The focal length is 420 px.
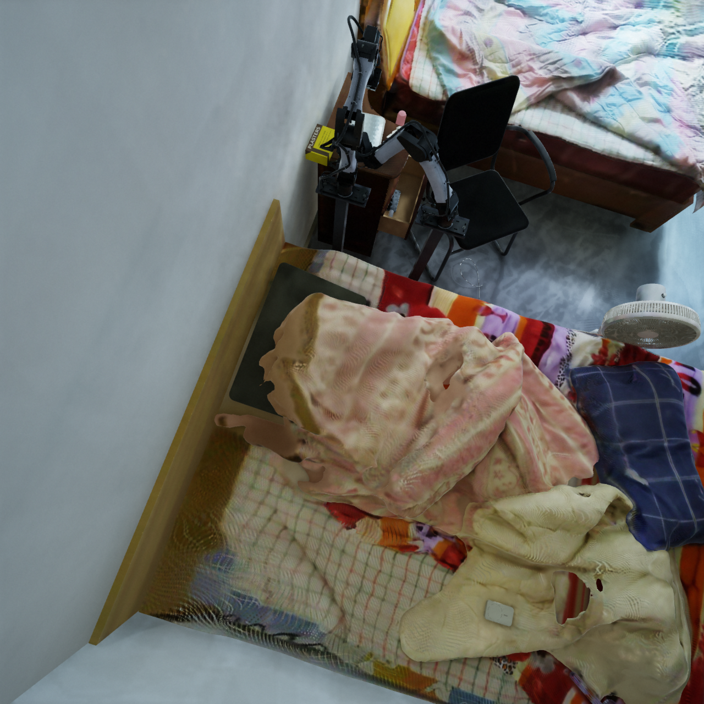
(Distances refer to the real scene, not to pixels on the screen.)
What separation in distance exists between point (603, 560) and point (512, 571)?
307 mm

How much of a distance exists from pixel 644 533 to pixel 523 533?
428 mm

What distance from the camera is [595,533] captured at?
1530 mm

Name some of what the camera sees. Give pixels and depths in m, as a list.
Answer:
- black chair [490, 219]: 2.232 m
- pink patterned quilt [369, 411]: 1.527 m
- blue checked pillow [645, 427]: 1.666 m
- white magnetic power bank [496, 608]: 1.515 m
- cream crumpled cloth [593, 550]: 1.497 m

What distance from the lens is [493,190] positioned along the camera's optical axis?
7.512ft

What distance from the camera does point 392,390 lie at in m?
1.553

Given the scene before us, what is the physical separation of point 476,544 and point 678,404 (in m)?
1.029

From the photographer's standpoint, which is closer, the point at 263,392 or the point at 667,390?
the point at 263,392

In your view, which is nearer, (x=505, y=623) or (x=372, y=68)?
(x=372, y=68)

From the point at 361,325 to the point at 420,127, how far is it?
705mm

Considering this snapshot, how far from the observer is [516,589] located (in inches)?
60.55

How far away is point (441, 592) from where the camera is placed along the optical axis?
1563 mm

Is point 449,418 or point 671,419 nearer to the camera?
point 449,418

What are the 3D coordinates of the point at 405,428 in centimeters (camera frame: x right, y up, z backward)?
(19.5, -28.2, -154.4)

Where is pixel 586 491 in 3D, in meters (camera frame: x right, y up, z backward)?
(0.876, -0.524, -1.572)

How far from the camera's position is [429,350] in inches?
64.39

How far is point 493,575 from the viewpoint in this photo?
5.044ft

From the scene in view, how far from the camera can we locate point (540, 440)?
1.680m
